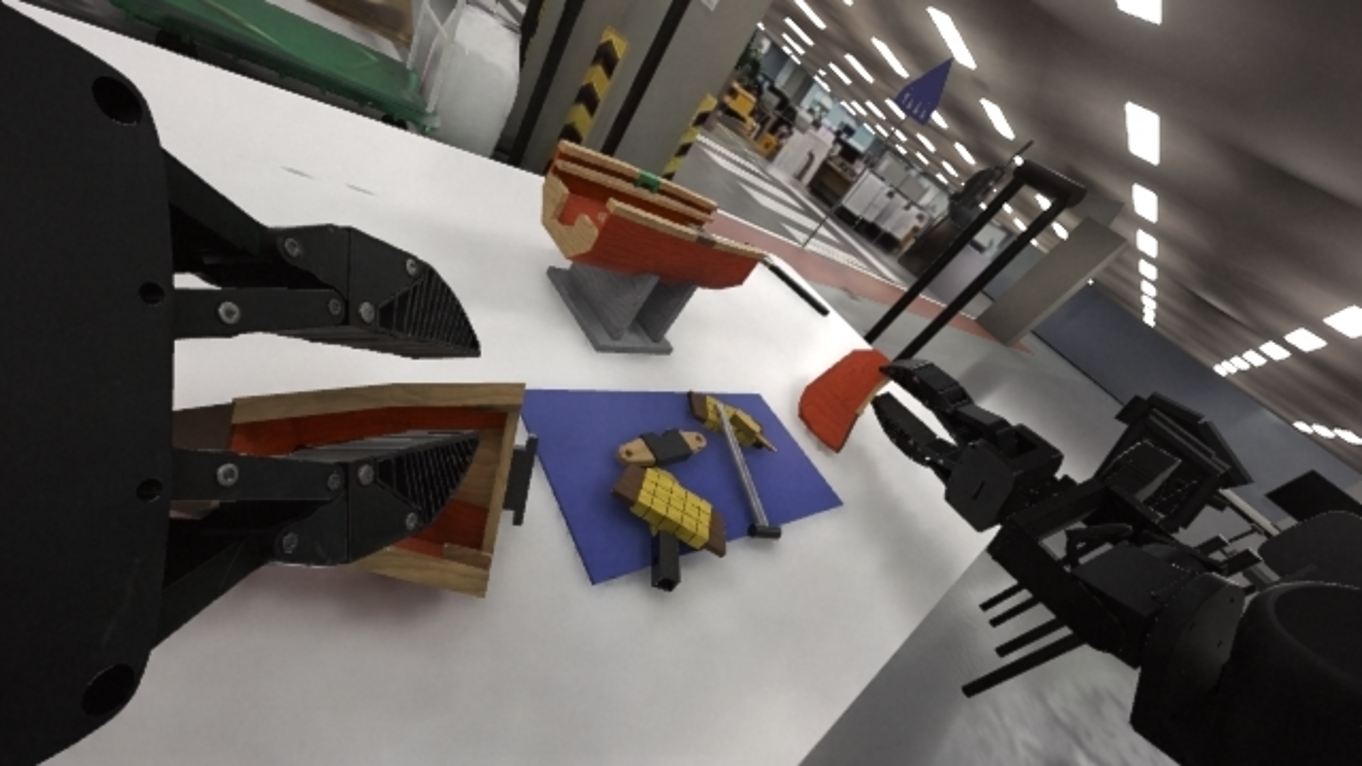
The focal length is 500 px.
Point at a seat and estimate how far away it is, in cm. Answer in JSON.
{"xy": [696, 533], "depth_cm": 27.8}
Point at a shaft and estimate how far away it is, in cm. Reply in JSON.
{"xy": [758, 513], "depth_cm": 33.8}
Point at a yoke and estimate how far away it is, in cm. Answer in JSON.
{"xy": [660, 450], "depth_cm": 32.5}
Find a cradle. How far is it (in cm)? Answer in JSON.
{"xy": [607, 320], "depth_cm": 40.1}
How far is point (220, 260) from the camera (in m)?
0.10
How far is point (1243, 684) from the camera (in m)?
0.27
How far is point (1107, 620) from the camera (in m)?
0.32
